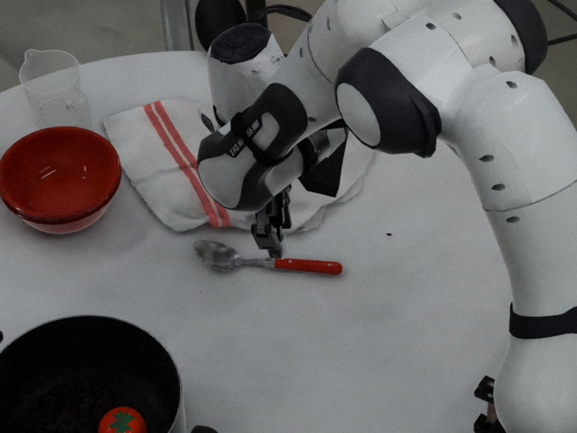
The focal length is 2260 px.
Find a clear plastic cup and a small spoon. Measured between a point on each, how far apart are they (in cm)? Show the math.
Clear plastic cup: pixel (42, 88), depth ~ 309.6 cm
Small spoon: pixel (219, 253), depth ~ 290.8 cm
Difference in the image plane ~ 32.9 cm
Depth difference = 309.6 - 290.8 = 18.8 cm
Total distance = sqrt(difference in the image plane**2 + depth difference**2) = sqrt(32.9**2 + 18.8**2) = 37.9 cm
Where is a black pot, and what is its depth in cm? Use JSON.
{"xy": [97, 354], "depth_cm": 278.6}
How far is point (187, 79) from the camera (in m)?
3.119
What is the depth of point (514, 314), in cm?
215.0
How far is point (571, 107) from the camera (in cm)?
401.0
